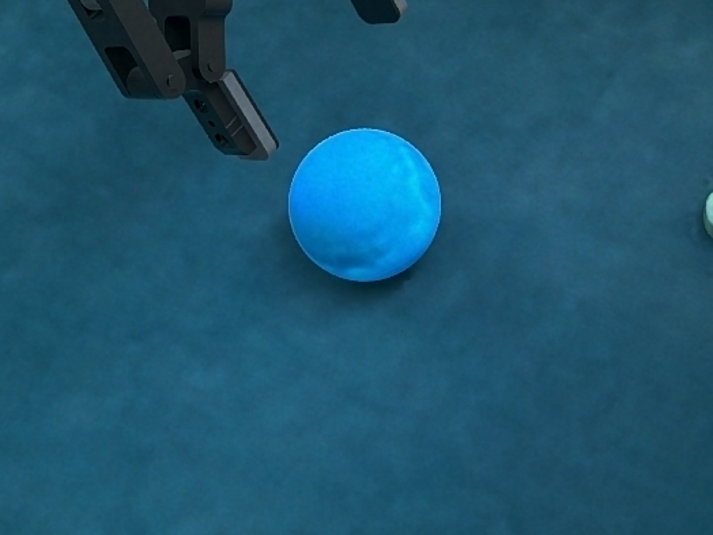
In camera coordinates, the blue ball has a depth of 688 millimeters.
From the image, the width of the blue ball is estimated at 62 millimeters.
